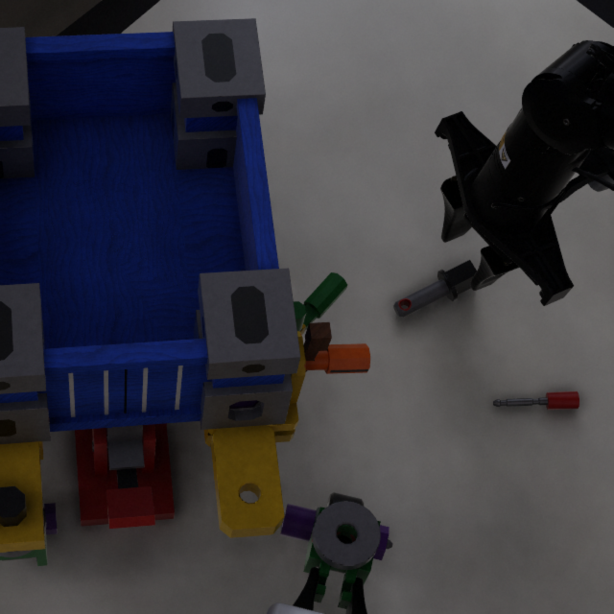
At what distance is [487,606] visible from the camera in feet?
4.122

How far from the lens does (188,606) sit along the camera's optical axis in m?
1.232

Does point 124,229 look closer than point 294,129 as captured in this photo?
Yes

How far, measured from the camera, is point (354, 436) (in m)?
1.304

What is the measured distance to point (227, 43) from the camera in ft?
3.900

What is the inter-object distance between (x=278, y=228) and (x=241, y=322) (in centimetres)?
29.8

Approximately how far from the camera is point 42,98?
123.1 centimetres

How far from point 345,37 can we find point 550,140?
38.0 cm

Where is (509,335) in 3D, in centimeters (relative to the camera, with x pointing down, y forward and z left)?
(2.3, 135.7, -16.6)

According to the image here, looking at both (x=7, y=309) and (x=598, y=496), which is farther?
(x=598, y=496)

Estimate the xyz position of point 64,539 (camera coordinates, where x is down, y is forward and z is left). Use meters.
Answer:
(0.174, 1.244, 0.181)

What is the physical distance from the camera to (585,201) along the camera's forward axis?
1.420 m

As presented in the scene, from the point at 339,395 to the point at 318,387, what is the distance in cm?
1.8

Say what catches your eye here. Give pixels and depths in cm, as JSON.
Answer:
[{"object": "wedge", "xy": [318, 339], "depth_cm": 112.4}, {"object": "gray round disc", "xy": [352, 555], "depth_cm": 115.0}, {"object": "kingpin", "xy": [449, 282], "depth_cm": 134.2}]

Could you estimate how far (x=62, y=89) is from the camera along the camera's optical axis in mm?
1224

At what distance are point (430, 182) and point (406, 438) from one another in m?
0.235

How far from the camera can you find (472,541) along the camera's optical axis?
127.8 centimetres

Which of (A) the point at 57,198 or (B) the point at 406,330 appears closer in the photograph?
(A) the point at 57,198
